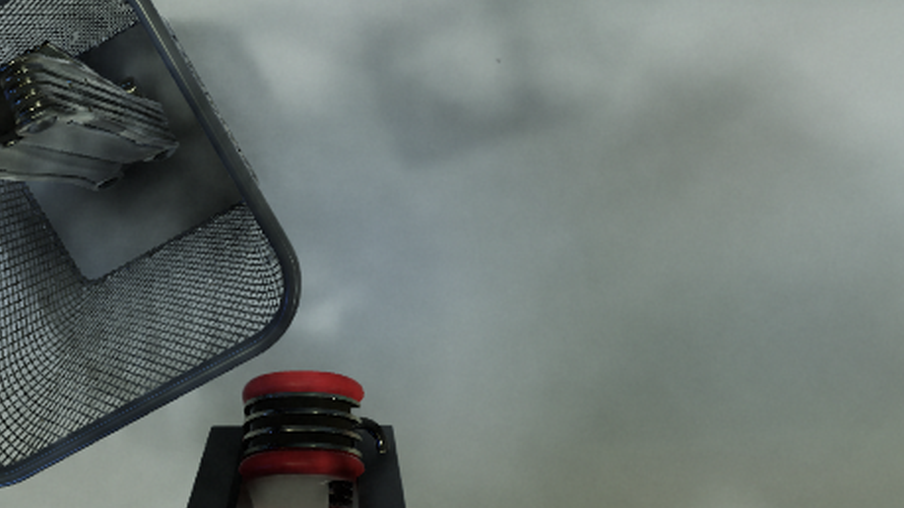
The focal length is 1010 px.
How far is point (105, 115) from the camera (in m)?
0.259
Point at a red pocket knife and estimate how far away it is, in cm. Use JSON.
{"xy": [310, 424], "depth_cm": 15.0}
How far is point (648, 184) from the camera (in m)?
0.332
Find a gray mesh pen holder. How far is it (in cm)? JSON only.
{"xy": [73, 211], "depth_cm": 33.0}
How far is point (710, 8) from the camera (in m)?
0.324
